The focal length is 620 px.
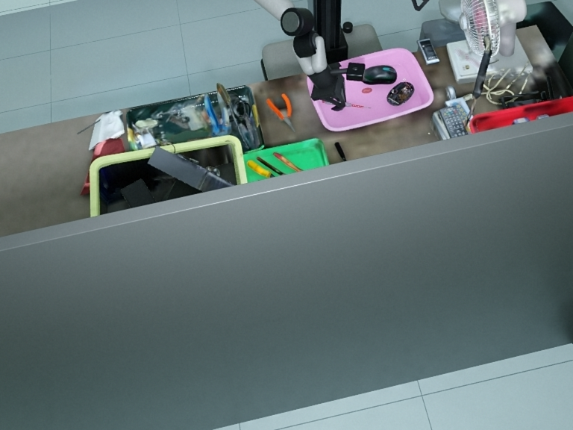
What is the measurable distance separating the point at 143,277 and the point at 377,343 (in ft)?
2.54

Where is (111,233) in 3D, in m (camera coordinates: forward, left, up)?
(0.775, 0.219, -0.023)

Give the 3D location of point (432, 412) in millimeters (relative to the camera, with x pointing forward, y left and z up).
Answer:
(1979, -467, -631)

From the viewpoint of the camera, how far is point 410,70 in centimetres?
172.2

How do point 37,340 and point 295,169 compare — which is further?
point 295,169

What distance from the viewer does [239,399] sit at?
1708 mm

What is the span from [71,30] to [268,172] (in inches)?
68.57

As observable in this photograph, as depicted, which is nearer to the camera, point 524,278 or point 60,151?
point 524,278

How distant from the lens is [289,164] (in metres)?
1.60

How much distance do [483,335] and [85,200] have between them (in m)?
1.12

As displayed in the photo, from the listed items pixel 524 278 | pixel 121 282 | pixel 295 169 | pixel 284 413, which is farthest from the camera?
pixel 284 413

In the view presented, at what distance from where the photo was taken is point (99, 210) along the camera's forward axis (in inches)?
58.75

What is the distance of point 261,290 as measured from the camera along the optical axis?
1051 mm

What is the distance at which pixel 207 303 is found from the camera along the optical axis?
1.05m

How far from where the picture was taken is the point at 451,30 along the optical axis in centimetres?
207.0

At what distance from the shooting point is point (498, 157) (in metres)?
0.83

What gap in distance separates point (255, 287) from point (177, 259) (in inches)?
7.66
